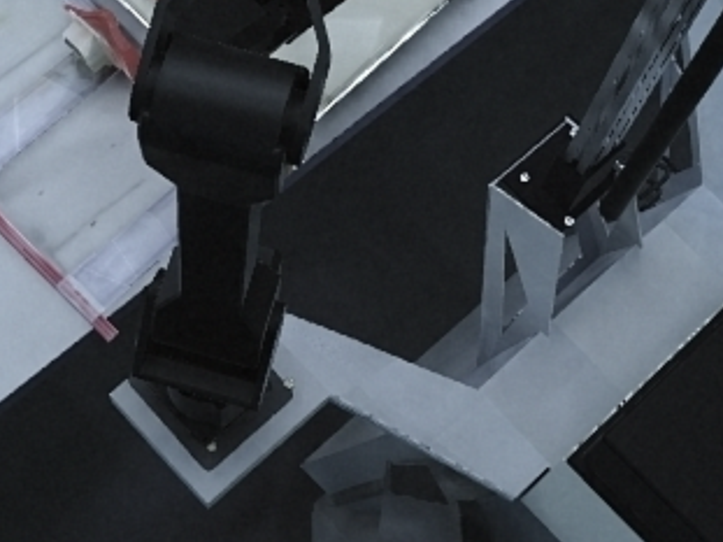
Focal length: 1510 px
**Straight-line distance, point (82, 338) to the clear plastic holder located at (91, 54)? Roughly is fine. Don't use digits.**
twenty-one centimetres

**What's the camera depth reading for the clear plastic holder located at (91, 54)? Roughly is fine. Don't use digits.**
one hundred twelve centimetres

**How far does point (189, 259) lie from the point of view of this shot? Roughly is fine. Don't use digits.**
eighty-four centimetres

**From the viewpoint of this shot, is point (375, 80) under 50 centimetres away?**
no

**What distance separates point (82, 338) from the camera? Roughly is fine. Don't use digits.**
one hundred nine centimetres

